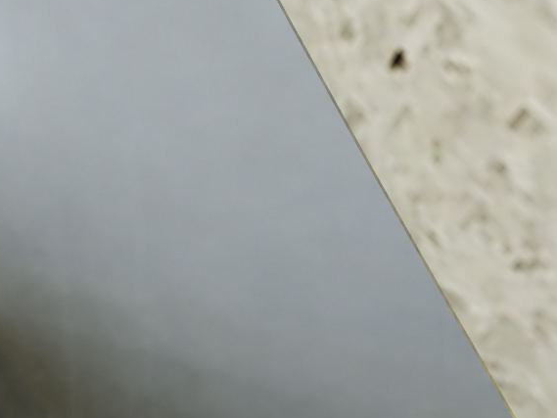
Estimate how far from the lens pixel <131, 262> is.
Approx. 8.1 centimetres.
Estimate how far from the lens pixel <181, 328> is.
Approx. 8.1 centimetres.
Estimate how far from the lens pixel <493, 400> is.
Approx. 6.8 centimetres.
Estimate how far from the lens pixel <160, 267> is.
Approx. 7.9 centimetres.
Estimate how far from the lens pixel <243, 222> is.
Approx. 7.3 centimetres.
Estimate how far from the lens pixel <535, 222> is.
Approx. 12.9 centimetres.
